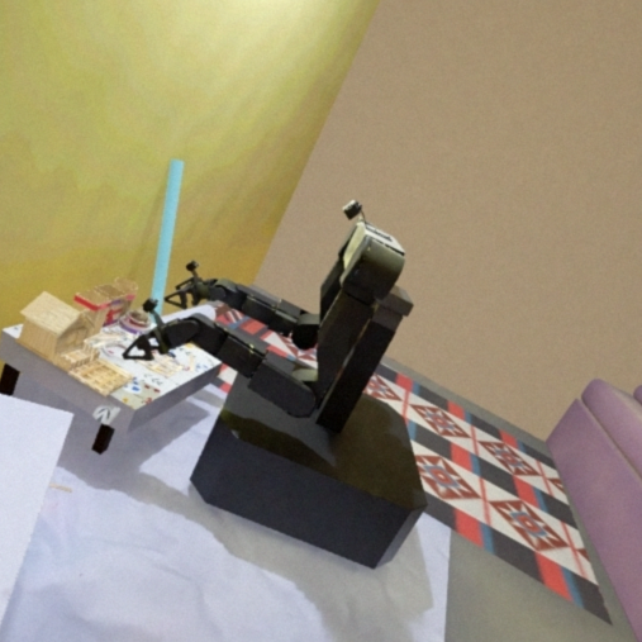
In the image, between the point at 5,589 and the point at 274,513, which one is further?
the point at 274,513

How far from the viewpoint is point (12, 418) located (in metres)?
0.953

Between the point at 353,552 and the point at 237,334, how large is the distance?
0.650 m

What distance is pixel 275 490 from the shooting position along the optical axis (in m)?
1.288

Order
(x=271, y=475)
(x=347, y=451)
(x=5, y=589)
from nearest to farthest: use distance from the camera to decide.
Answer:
(x=5, y=589) → (x=271, y=475) → (x=347, y=451)

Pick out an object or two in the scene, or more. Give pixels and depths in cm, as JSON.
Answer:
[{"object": "long light blue tube", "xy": [171, 210], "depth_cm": 167.5}, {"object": "wooden stick house", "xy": [61, 331], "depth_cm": 124.6}]

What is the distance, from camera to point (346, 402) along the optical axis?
1.463 metres

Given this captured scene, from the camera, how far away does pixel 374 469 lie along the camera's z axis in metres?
1.401

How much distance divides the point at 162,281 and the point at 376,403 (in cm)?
85.1

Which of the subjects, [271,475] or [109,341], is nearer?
[271,475]

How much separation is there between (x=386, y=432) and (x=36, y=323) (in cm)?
104.7

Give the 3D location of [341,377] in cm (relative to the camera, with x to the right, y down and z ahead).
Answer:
(5.7, 16.0, 144.1)

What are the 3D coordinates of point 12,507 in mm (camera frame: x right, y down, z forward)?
(-471, 284, 788)

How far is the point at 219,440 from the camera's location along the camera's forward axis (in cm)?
128.6

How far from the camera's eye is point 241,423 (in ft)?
4.296

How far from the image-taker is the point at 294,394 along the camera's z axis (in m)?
1.242

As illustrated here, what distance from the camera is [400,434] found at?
1.676 meters

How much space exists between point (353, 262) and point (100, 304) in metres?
0.726
